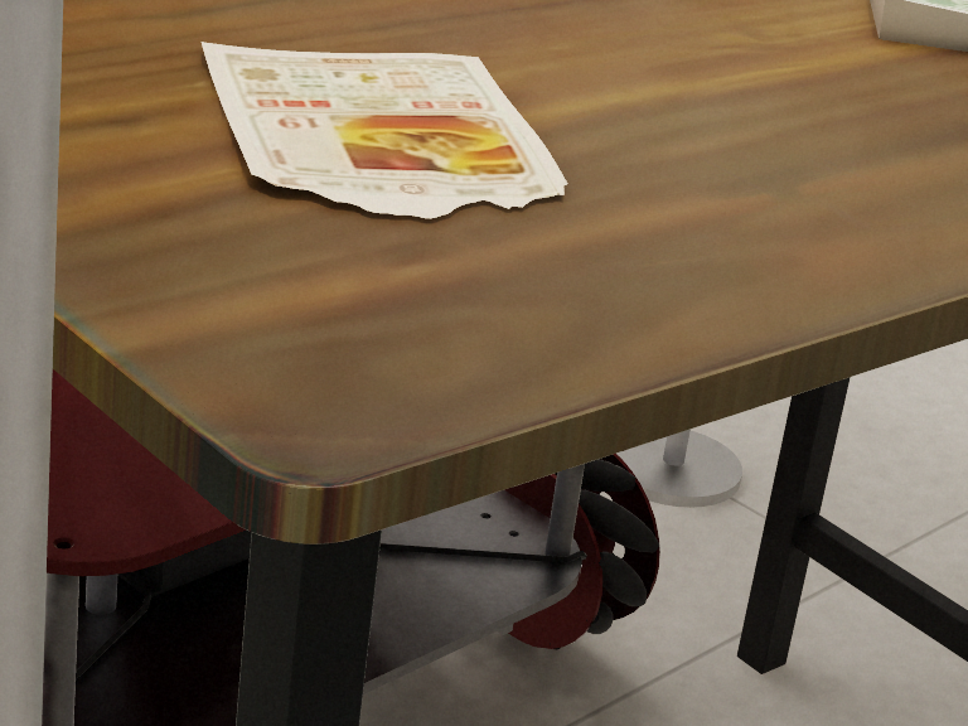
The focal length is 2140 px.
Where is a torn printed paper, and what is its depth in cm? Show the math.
Pixel: (416, 164)
Endpoints: (230, 125), (540, 141)
Span in the image = √((540 - 230)² + (141 - 125)²) = 310 px
Actual span ≈ 12.6 cm
Distance = focal length × actual span / span in the image = 2140 × 12.6 / 310 = 87.0 cm
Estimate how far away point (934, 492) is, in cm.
218.4
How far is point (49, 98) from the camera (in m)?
0.408
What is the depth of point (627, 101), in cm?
94.4
